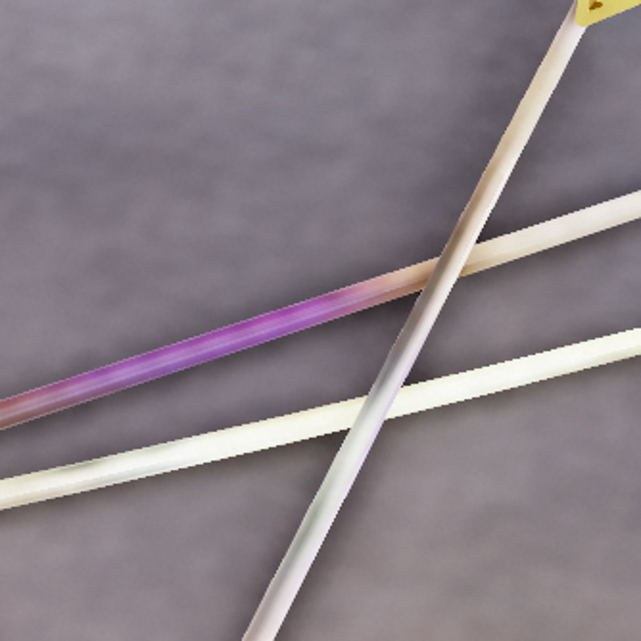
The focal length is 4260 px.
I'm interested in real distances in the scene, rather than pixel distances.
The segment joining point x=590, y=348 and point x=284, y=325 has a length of ten centimetres.
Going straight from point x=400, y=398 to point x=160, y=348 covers eight centimetres.
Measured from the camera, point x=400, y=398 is one hundred thirty centimetres away.
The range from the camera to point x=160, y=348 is one hundred thirty-two centimetres.
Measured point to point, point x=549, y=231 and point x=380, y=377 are eight centimetres apart.
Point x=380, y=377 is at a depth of one hundred thirty centimetres.
